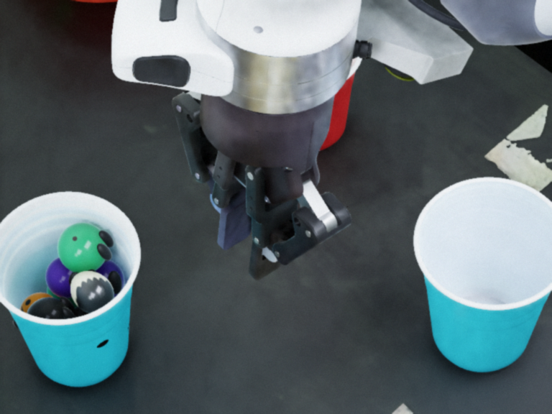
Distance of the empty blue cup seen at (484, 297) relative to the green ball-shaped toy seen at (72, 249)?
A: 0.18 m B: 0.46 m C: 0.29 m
C

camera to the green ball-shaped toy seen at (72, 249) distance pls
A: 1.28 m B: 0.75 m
A

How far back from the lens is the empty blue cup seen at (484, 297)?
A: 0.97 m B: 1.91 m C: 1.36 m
C

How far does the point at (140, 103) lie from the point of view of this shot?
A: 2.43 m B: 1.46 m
B

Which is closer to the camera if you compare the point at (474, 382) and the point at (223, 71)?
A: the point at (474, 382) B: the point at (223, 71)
B

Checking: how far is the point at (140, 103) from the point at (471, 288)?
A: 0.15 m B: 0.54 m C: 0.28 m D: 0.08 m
C

